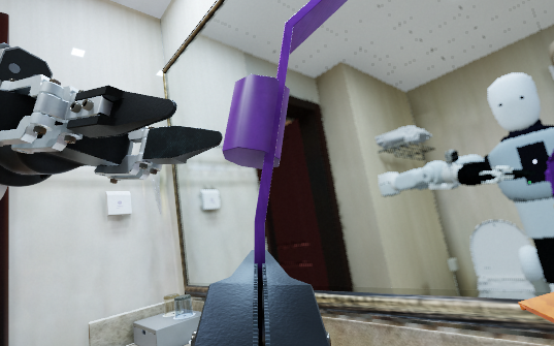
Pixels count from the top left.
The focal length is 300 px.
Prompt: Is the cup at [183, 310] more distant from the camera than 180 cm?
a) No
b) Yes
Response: a)

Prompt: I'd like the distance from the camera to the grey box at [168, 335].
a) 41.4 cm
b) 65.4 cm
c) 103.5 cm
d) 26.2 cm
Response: c)

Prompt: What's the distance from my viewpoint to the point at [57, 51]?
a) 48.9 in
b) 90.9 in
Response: a)

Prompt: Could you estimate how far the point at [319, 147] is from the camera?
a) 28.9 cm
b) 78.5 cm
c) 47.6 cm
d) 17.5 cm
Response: b)

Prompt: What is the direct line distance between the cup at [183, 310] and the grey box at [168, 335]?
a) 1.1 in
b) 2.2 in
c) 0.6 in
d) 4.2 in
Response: d)

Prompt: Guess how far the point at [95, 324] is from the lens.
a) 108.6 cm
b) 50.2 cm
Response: a)

